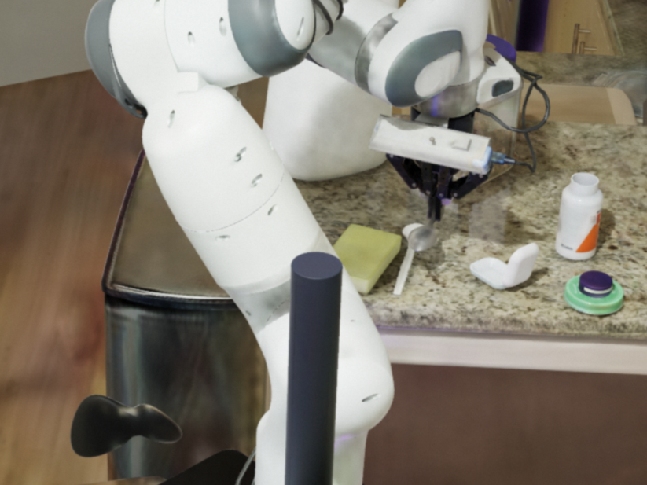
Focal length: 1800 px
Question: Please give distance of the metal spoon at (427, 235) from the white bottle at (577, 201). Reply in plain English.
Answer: It comes to 0.20 metres.

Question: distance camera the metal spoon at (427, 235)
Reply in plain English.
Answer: That's 2.15 metres.

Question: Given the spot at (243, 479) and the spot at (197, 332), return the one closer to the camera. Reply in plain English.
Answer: It looks like the spot at (243, 479) is nearer.

